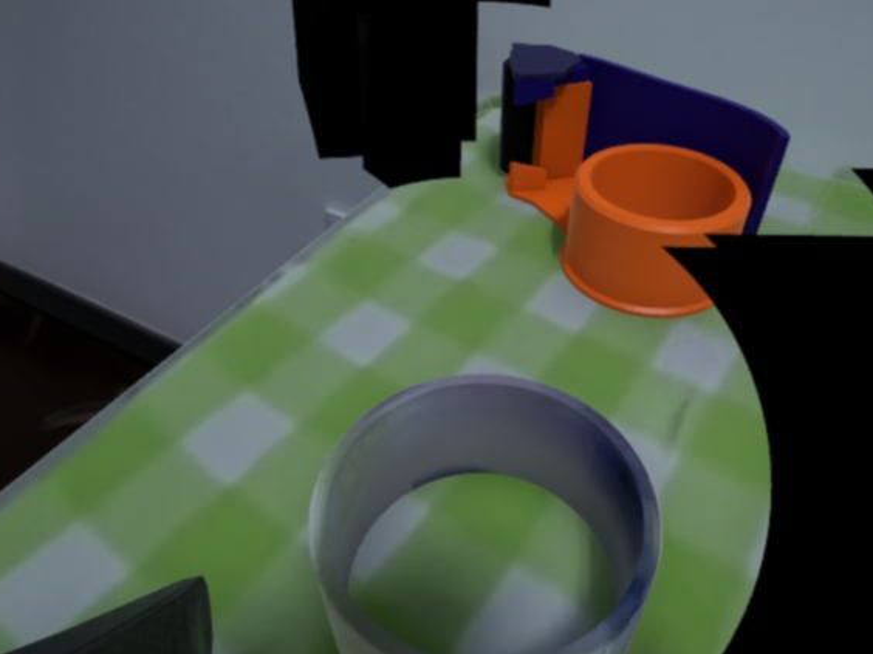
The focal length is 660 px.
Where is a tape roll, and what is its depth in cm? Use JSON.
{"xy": [415, 441], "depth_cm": 19.7}
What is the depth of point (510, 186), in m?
0.348
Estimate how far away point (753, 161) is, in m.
0.283
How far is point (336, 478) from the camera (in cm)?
16.6
